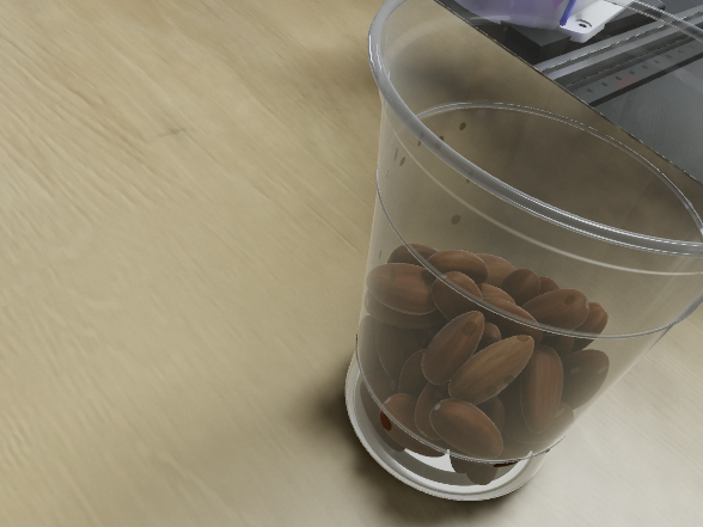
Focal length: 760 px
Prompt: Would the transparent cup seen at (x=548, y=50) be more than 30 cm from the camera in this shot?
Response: no

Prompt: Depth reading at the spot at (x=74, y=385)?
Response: around 22.3 cm

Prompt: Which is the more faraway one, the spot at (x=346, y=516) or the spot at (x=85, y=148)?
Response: the spot at (x=85, y=148)

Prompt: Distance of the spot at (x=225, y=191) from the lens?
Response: around 29.5 cm

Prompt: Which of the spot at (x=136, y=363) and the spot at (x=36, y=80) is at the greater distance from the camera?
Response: the spot at (x=36, y=80)

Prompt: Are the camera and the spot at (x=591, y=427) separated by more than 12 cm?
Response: yes

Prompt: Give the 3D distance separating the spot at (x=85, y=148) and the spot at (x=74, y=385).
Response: around 11.2 cm

